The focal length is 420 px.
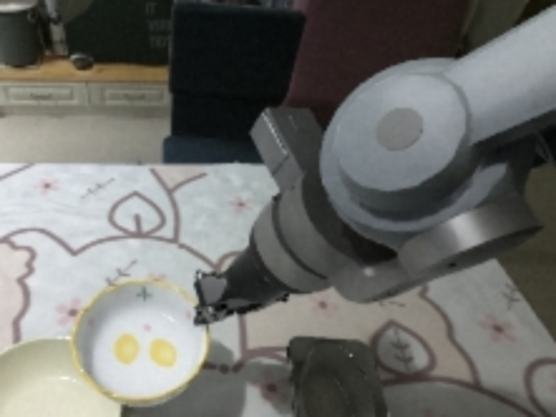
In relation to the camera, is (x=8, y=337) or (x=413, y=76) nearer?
(x=413, y=76)

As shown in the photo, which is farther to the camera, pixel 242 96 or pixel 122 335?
pixel 242 96

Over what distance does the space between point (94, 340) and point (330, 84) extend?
74.39 inches

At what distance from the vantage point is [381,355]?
600 mm

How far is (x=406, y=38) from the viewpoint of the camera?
213.7 centimetres

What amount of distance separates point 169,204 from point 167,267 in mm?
147

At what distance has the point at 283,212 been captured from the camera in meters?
0.28

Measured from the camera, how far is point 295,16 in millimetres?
1272

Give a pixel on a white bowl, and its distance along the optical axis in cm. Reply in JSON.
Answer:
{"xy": [144, 335], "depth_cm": 44.6}

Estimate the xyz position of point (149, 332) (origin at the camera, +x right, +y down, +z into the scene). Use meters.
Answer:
(-0.151, 0.144, 0.450)

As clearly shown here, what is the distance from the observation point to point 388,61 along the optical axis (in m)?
2.17

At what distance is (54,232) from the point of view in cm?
62.9

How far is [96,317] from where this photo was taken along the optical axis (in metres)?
0.43

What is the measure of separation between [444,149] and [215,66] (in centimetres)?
121.7

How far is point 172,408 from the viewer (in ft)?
1.54

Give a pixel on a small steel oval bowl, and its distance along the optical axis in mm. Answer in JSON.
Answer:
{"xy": [330, 383], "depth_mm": 535}

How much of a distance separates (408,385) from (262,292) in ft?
1.13

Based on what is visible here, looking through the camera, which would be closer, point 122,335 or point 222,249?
point 122,335

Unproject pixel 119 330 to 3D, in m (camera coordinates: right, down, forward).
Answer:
(-0.185, 0.141, 0.443)
